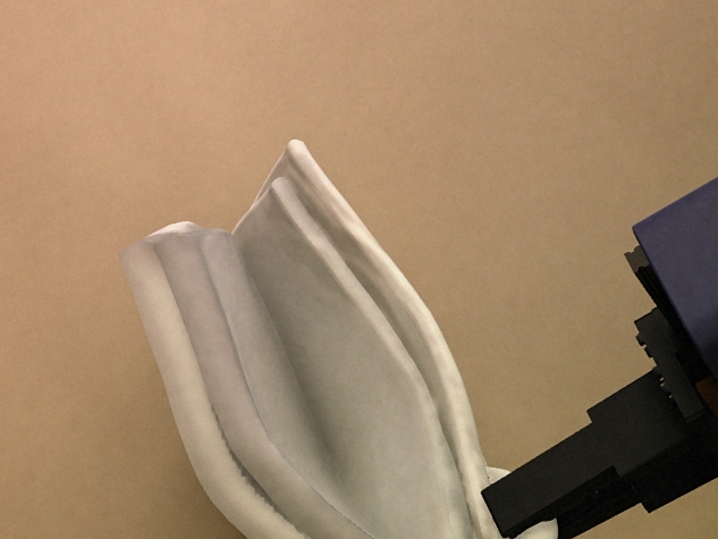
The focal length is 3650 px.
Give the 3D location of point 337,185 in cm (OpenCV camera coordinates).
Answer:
(-0.7, -2.7, 118.2)

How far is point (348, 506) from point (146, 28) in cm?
19.3

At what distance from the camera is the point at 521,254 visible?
117.3cm

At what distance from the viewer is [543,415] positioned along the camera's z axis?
1.152 metres

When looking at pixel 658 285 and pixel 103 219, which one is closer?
pixel 658 285

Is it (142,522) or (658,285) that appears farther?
(142,522)

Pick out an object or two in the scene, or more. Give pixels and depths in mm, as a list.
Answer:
- folded white towel (380, 435): 1094 mm

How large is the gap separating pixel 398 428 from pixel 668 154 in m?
0.160

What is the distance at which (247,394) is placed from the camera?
1063mm

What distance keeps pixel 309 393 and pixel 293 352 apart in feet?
0.047

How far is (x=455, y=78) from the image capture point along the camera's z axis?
1.196m

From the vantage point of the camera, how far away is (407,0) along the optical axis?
1.206 m

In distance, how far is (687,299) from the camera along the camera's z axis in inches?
38.38

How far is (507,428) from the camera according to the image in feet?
3.776

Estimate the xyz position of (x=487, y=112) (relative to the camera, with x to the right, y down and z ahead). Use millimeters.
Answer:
(42, -51, 1191)

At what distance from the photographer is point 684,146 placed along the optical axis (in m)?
1.187

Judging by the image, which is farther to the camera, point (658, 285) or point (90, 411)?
point (90, 411)

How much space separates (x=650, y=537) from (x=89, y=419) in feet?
0.592
